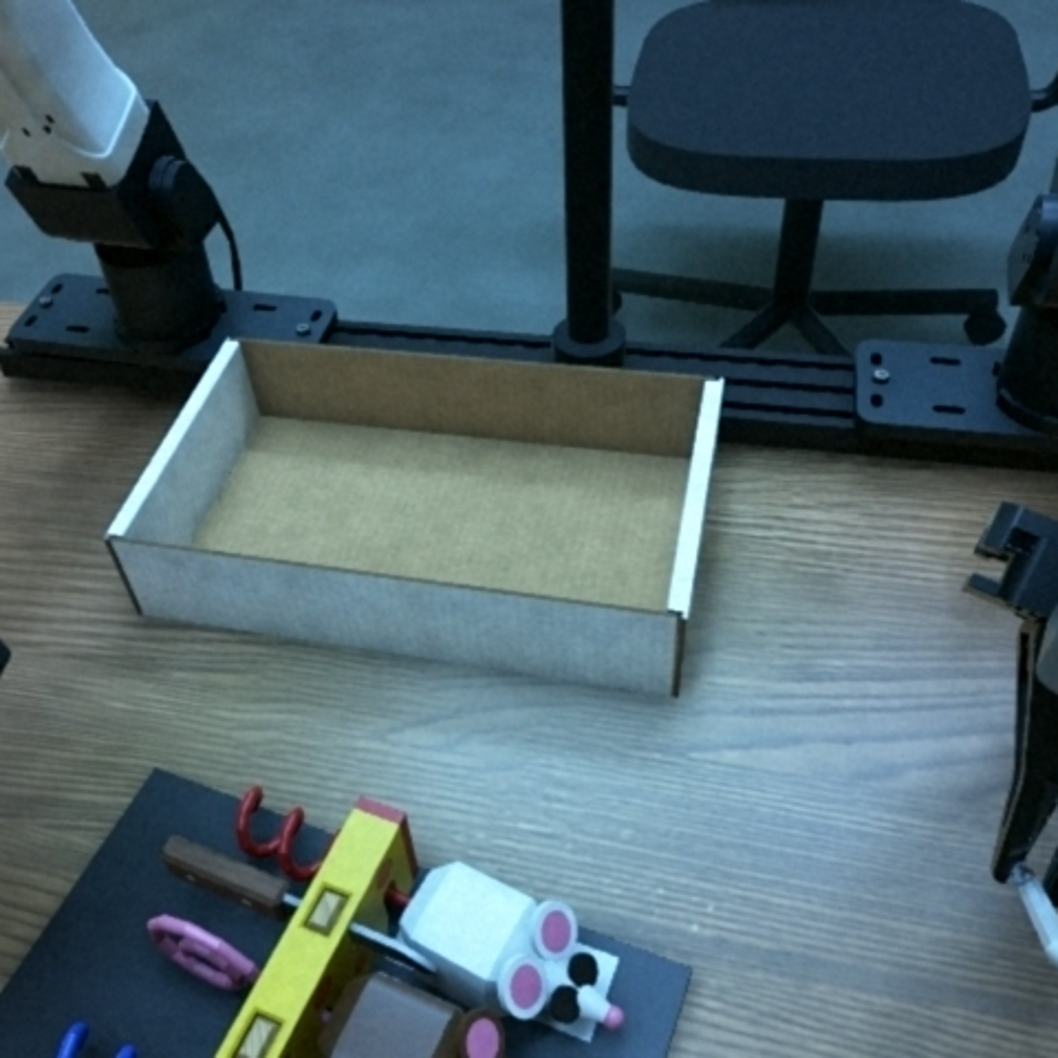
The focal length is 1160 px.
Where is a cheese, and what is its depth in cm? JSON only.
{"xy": [349, 867], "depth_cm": 43.3}
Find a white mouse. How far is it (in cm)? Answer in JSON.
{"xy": [450, 915], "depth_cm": 42.2}
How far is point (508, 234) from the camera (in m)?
2.17
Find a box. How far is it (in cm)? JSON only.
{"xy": [336, 527], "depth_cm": 62.8}
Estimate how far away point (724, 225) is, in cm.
211.1
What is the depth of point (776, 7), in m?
1.62
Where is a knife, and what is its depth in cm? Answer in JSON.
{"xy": [199, 858], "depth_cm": 44.6}
